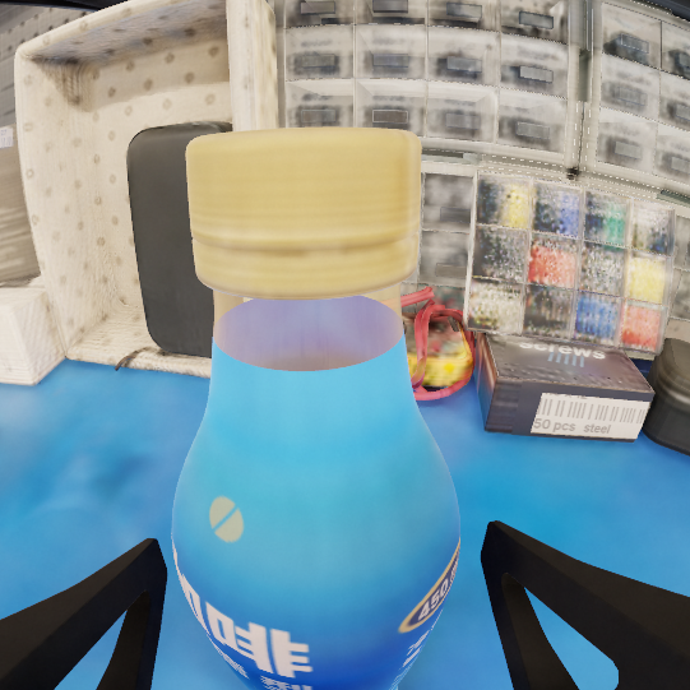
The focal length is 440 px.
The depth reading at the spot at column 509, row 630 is 3.4 in.
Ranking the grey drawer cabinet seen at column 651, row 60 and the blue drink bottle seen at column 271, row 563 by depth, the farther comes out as the grey drawer cabinet.
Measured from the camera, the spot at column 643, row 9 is 9.7 in away.
